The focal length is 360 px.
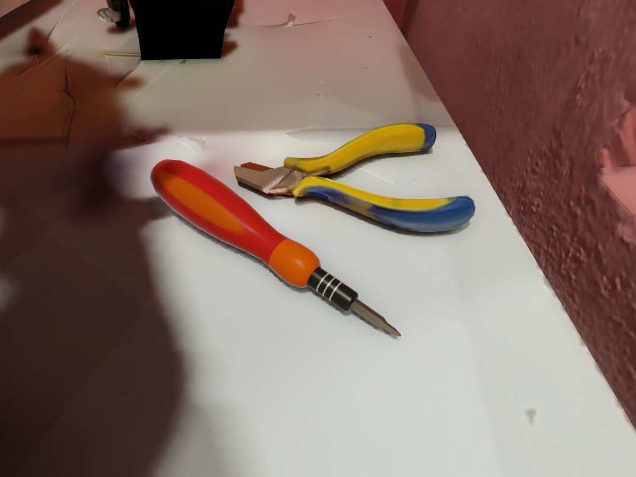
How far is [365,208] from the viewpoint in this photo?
6.74 inches

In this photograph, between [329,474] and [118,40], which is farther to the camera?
[118,40]

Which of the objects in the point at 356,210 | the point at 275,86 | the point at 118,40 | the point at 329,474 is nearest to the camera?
the point at 329,474

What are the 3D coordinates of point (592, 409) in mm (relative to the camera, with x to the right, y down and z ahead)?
(101, 63, 126)

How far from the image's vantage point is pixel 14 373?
0.132m

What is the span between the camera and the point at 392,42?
312 millimetres

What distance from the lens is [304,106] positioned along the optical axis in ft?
0.800

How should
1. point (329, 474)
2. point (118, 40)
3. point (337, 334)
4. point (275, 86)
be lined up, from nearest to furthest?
point (329, 474), point (337, 334), point (275, 86), point (118, 40)

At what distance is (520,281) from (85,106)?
0.267 metres

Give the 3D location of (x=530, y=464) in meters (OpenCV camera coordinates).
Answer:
(0.071, 0.075, 0.115)

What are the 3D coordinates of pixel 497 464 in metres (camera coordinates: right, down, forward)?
(0.059, 0.074, 0.115)

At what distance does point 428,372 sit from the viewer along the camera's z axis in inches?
5.28

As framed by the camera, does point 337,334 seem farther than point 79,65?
No

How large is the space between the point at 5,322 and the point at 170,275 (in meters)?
0.059

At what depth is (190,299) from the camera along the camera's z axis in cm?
15.2

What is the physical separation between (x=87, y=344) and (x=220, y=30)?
22.4cm

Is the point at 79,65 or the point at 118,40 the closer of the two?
the point at 79,65

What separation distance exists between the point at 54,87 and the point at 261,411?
9.79 inches

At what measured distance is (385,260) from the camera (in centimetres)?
16.6

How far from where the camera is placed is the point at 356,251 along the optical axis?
0.169m

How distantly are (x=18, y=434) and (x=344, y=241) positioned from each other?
13.3 cm

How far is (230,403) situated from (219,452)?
0.015 metres

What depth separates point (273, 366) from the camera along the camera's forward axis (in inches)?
5.30
